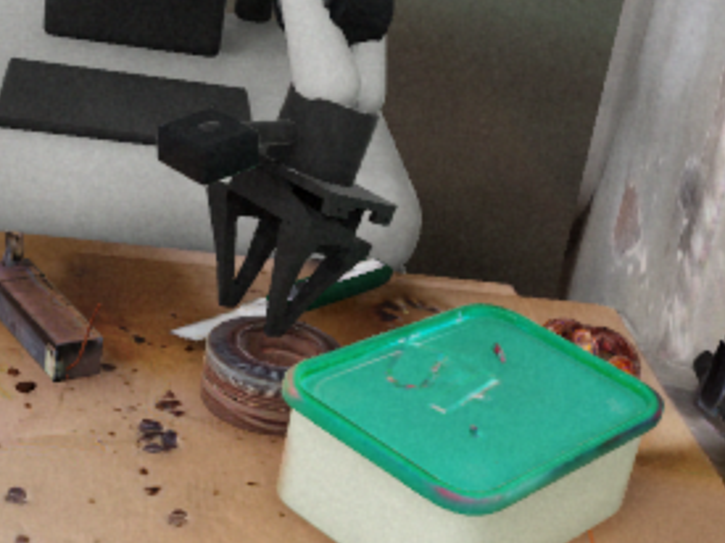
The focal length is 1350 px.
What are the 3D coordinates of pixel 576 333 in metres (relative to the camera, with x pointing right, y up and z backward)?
(0.148, -0.043, -0.927)

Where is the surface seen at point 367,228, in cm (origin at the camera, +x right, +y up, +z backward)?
(0.4, 3.4, -105.2)

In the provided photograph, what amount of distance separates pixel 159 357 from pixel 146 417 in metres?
0.073

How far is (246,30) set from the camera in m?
1.366

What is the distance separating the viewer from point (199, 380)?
2.769 ft

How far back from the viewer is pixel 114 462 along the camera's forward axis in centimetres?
75.0

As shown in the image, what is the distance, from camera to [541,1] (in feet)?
8.498

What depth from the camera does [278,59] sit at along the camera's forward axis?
1297 millimetres

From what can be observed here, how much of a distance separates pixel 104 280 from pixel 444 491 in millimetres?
382

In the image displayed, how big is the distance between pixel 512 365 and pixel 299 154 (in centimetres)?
17.4

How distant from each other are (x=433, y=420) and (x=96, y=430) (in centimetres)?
20.0

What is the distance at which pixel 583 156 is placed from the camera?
179.7 cm

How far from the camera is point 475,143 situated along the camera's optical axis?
176.6 cm

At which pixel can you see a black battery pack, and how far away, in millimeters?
(38, 314), 825 millimeters

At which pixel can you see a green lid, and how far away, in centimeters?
(523, 441), 70.7 centimeters

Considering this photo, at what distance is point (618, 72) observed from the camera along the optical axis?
1133 millimetres
